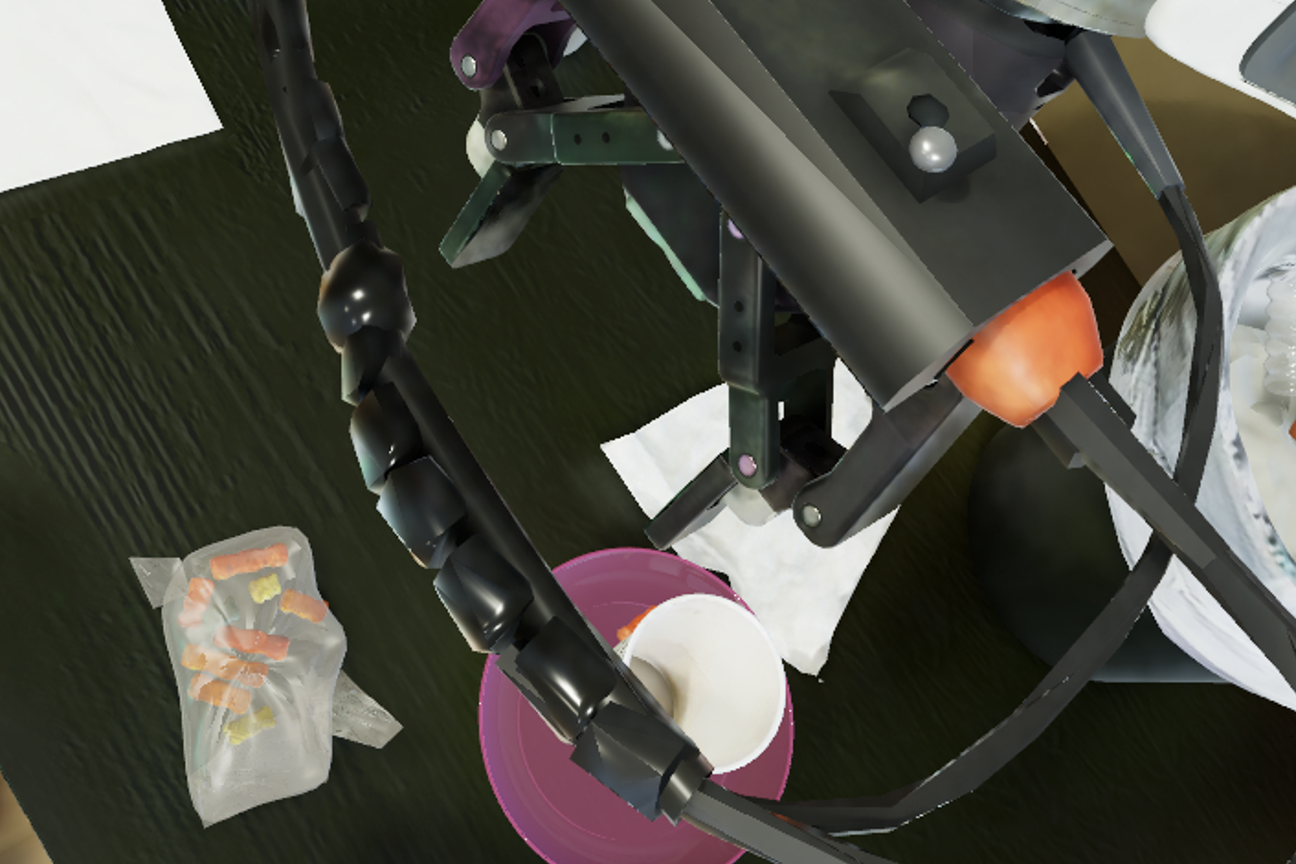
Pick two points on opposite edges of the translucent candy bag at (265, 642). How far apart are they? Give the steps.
True span ≈ 13.5 cm
Edge pixels: (238, 535), (304, 792)
Span in the image = sqrt((304 - 238)^2 + (792 - 535)^2) = 265 px
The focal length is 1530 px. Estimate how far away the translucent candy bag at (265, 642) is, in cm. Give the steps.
Distance from the camera = focal length * true span / span in the image = 1530 * 13.5 / 265 = 77.9 cm
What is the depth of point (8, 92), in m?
0.842
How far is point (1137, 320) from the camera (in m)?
0.802
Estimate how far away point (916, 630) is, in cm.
94.6
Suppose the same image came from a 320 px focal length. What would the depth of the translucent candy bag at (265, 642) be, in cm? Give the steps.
Distance from the camera = focal length * true span / span in the image = 320 * 13.5 / 265 = 16.3 cm
